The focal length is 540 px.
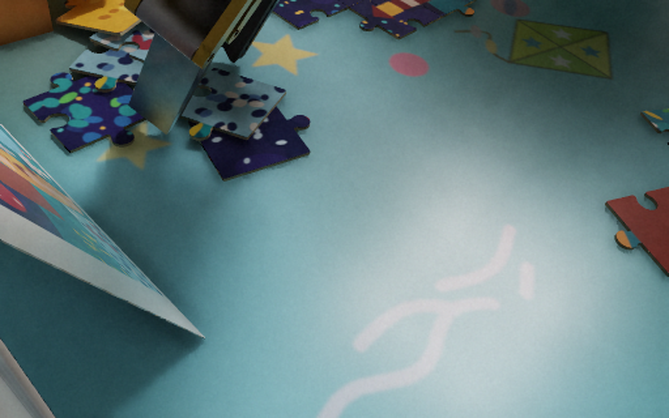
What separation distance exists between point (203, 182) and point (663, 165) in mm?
246

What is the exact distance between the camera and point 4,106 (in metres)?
0.26

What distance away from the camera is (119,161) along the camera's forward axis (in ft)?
0.81

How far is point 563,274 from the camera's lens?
236mm

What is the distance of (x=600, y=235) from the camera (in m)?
0.25

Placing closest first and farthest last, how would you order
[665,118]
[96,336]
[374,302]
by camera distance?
[96,336] < [374,302] < [665,118]

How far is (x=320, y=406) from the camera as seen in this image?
184 mm

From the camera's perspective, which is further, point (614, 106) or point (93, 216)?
point (614, 106)

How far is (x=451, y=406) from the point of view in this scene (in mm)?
190

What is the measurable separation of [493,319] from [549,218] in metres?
0.07

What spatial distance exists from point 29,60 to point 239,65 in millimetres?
109

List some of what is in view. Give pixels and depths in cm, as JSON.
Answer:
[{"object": "picture card", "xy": [32, 204], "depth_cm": 15.0}, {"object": "assembled puzzle", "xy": [395, 21], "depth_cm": 35.4}]

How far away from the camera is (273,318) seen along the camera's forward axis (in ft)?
0.67

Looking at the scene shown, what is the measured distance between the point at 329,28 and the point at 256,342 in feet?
0.73

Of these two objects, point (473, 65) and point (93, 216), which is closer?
point (93, 216)

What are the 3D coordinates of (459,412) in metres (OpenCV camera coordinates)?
(0.044, 0.072, 0.189)

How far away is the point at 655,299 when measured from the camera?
0.23m

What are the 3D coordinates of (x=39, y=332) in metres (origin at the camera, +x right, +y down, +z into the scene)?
(-0.103, 0.043, 0.189)
